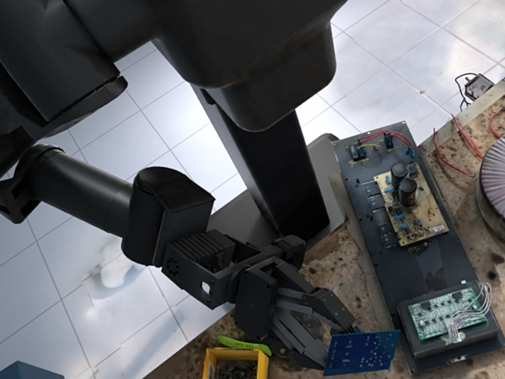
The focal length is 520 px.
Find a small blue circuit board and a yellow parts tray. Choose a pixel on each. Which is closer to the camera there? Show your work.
Small blue circuit board: pixel (354, 353), depth ≈ 55.0 cm
Yellow parts tray: pixel (213, 353), depth ≈ 84.2 cm
Comparison: 55.0 < 84.2
Closer: small blue circuit board
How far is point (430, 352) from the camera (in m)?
0.770
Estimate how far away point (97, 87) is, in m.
0.499
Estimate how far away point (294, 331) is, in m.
0.595
